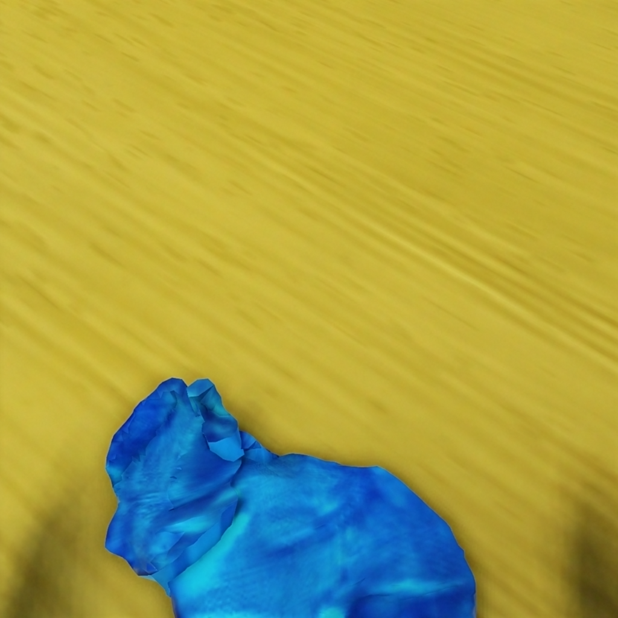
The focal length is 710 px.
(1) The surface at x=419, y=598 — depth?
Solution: approx. 0.083 m
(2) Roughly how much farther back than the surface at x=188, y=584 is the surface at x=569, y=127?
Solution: approx. 0.082 m
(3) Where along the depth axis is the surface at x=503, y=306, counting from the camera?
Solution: approx. 0.128 m
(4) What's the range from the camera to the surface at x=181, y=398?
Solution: approx. 0.093 m
